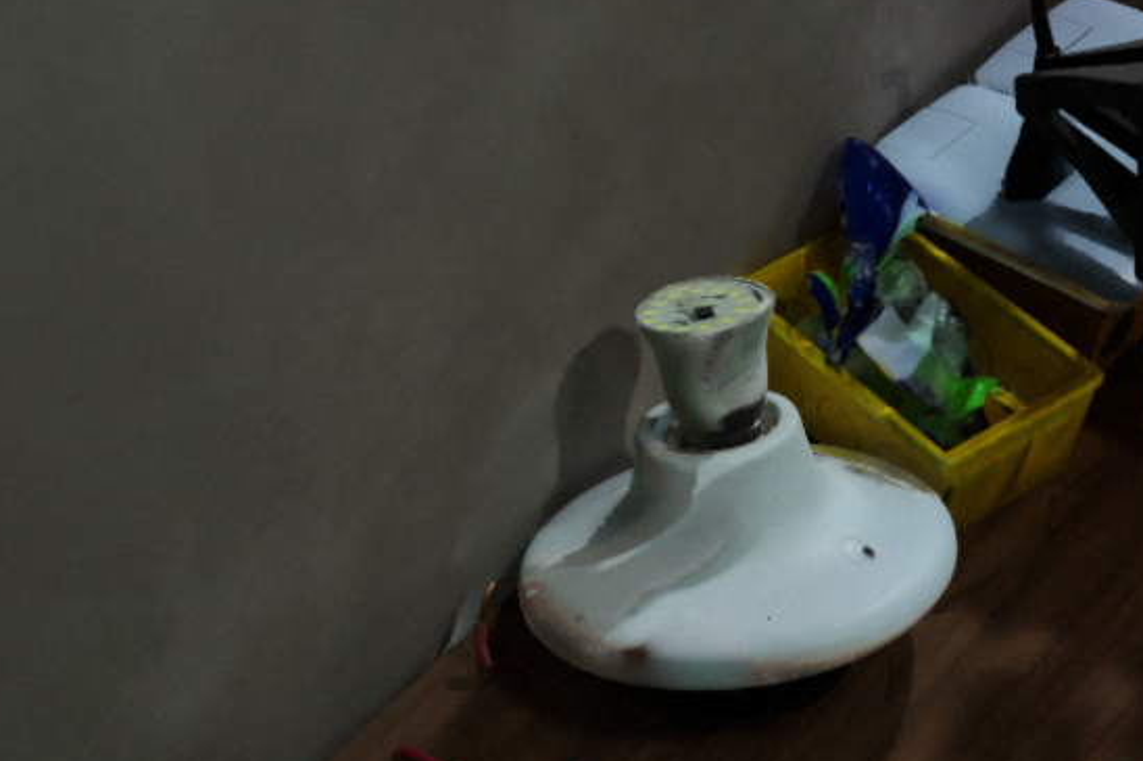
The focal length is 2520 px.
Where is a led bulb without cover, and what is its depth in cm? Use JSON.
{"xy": [718, 370], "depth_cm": 75.1}
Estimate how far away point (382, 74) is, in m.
0.67
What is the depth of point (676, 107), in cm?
79.7
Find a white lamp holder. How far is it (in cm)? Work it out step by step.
Location: (630, 555)
Endpoints: (631, 469), (848, 669)
Apparent span = √((848 − 631)² + (669 − 469)²) = 295 px
Real span ≈ 9.3 cm
Depth = focal length × real span / apparent span = 2520 × 9.3 / 295 = 79.4 cm
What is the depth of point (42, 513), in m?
0.61
